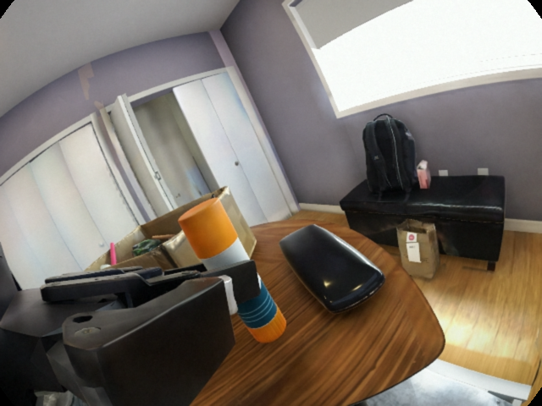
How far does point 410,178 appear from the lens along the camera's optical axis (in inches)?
54.04

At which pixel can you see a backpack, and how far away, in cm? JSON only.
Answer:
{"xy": [383, 143], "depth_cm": 141.6}

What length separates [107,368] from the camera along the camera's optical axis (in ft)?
0.074

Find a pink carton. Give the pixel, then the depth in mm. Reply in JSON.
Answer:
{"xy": [423, 183], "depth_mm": 1267}

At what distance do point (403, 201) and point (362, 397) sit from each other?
4.660 ft

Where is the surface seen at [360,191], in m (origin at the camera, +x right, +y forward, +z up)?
(0.714, 1.707, 0.091)

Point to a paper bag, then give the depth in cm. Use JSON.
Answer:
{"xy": [415, 233], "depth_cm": 107.1}

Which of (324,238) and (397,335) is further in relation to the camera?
(324,238)

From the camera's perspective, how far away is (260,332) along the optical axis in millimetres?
135

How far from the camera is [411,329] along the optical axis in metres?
0.122

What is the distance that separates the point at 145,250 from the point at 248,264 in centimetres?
24.3

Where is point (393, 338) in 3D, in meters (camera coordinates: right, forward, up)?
(0.086, 0.123, -0.096)

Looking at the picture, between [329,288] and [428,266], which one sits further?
[428,266]

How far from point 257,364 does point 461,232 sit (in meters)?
1.403

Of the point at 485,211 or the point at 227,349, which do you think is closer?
the point at 227,349

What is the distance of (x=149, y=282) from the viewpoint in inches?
2.83

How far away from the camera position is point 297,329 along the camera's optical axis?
0.173 m

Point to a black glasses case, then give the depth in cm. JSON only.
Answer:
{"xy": [317, 271], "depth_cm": 19.2}

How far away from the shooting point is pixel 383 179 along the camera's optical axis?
149.3 cm

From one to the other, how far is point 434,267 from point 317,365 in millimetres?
1427

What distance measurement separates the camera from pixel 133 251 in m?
0.293
